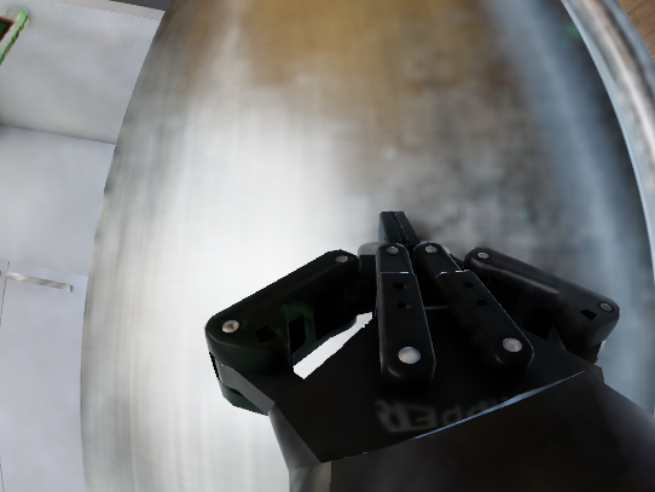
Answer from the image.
(1) Find the depth of the green carton at x=9, y=23.
Solution: 459 mm.
(2) Of the two, the spot at x=340, y=307 and the spot at x=487, y=65, which one is farther back?
Solution: The spot at x=487, y=65.
(3) hey which is further back, the spot at x=645, y=272 or the spot at x=77, y=166
Solution: The spot at x=77, y=166.
(4) Depth-wise, the spot at x=179, y=410 or the spot at x=179, y=160: which comes first?
Solution: The spot at x=179, y=410.
(5) Estimate the camera's range to the spot at x=85, y=356.
Solution: 277 mm.
